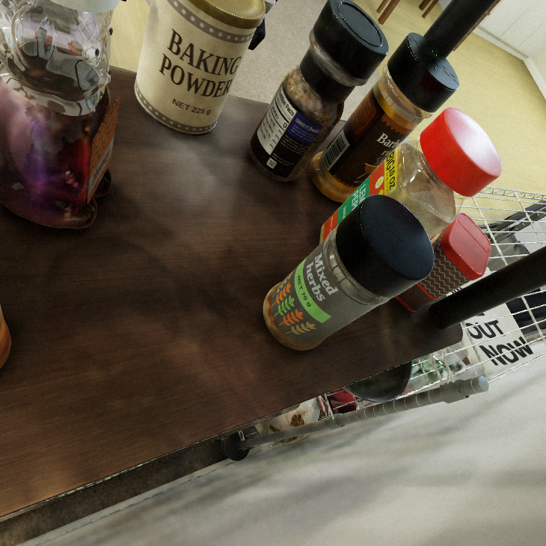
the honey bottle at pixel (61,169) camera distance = 19.9 cm
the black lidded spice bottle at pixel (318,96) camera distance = 29.5 cm
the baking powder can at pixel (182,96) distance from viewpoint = 30.2 cm
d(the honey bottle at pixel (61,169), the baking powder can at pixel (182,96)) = 13.6 cm
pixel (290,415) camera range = 98.1 cm
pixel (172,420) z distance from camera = 21.4 cm
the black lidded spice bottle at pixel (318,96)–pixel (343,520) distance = 35.5 cm
